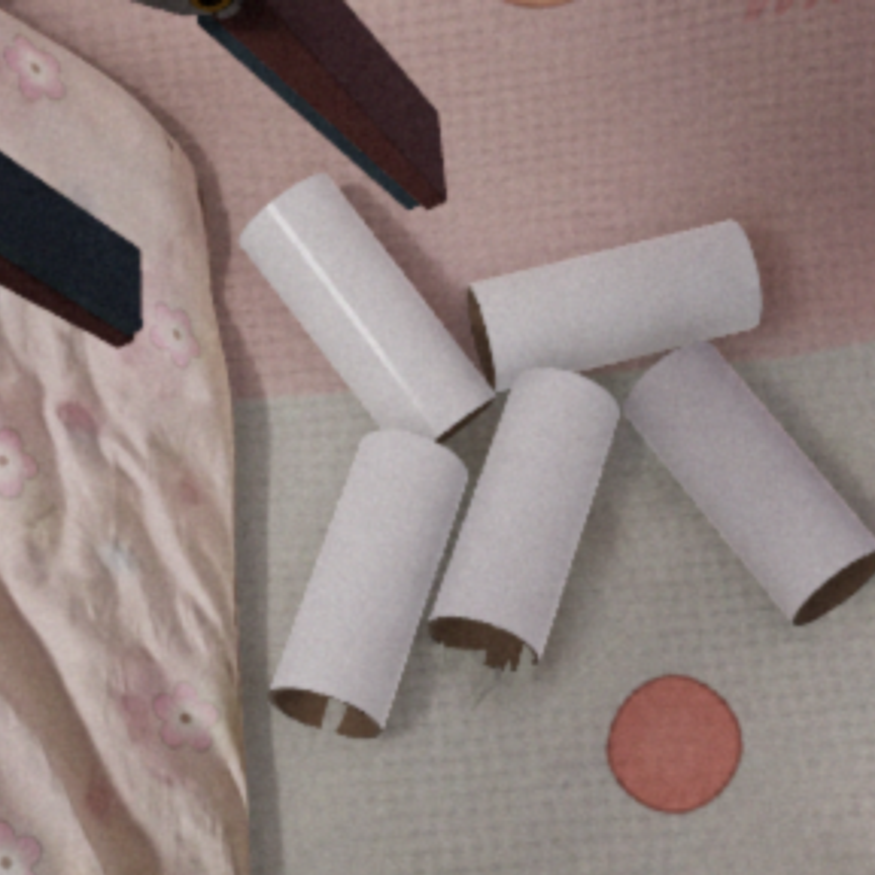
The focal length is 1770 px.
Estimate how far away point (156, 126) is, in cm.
63.2
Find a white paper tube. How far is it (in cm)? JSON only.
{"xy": [703, 399], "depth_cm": 62.2}
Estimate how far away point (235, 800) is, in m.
0.583
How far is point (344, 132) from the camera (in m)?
0.292
